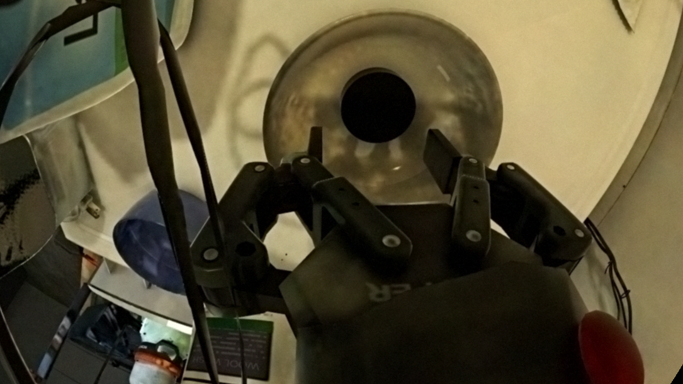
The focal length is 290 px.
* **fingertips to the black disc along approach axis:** 1.8 cm
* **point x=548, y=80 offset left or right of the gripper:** Right 15.4 cm
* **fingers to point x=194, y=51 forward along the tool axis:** 3.7 cm
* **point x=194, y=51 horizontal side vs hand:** Left
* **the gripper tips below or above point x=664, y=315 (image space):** Above
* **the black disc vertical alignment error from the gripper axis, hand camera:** Up 1.0 cm
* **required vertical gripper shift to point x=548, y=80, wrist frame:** Up 4.0 cm
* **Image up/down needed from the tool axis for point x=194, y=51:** Up
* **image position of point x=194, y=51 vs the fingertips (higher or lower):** Higher
